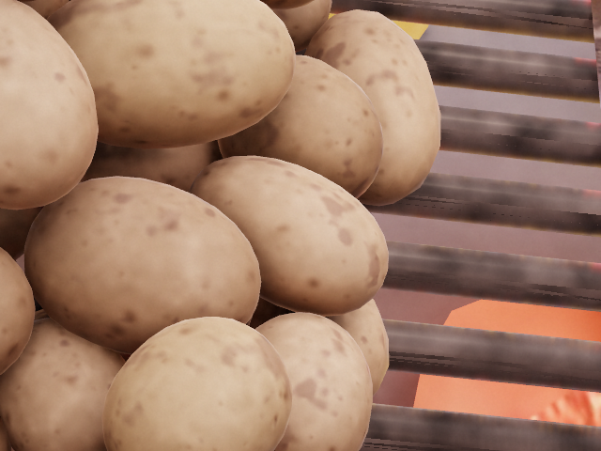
<question>If you measured straight from the point at x=295, y=373 to the point at x=435, y=79 with a ruler, what would you get? Give it in centimeters. Digits only.</question>
<answer>19.5</answer>
<question>Estimate the distance from the camera to the point at x=387, y=134. Give it in centimeters. Digits only.</question>
<answer>44.6</answer>
<question>Determine whether the point at x=435, y=79 or the point at x=502, y=443 is closer to the camera.</question>
<answer>point at x=502, y=443</answer>
